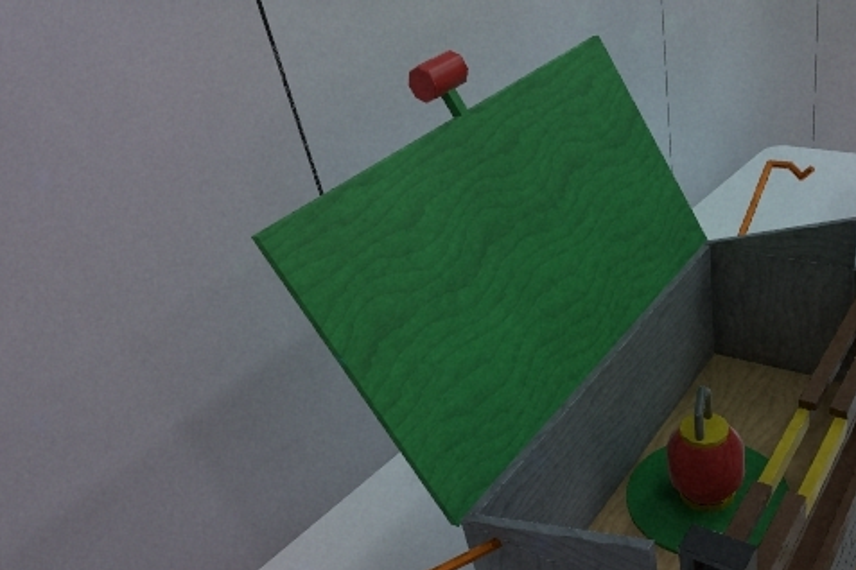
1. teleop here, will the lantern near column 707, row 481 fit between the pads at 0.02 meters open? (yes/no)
No
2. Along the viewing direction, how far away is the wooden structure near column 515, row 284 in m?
0.312
